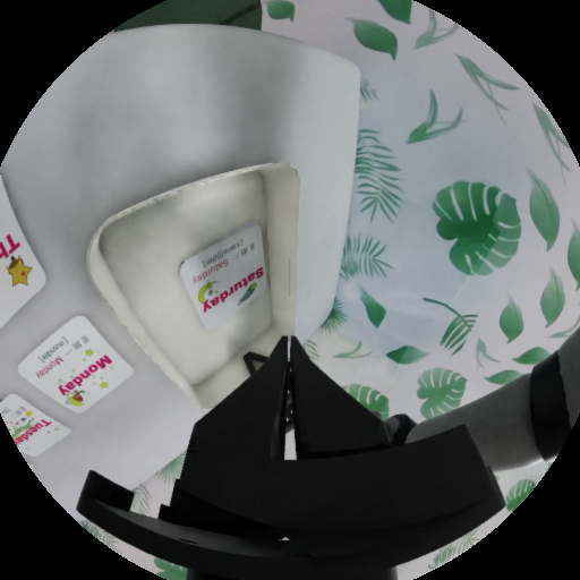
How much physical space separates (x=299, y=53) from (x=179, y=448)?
0.656 m

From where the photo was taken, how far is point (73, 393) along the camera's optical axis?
0.120 meters

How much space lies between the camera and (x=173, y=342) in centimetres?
20.7

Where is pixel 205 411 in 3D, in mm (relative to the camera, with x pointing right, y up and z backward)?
(-157, -227, -339)

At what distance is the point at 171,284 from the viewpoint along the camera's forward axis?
0.177m

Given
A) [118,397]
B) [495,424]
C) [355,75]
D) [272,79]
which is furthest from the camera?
[355,75]

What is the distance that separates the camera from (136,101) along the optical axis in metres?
0.078

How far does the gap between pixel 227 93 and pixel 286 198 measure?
11.8 cm

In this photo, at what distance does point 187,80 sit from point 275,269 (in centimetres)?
22.8

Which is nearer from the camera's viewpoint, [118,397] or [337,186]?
[118,397]

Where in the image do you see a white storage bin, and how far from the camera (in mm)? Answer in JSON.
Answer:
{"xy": [152, 300], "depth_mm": 167}

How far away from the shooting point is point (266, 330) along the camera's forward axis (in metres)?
0.348

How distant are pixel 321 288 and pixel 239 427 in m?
0.427

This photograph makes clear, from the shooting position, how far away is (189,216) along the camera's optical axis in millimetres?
161

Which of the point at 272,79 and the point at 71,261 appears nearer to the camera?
the point at 71,261

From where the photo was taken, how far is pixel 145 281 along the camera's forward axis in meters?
0.154

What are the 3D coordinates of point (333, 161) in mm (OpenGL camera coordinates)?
(64, 187, -274)

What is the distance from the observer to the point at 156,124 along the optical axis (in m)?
0.100
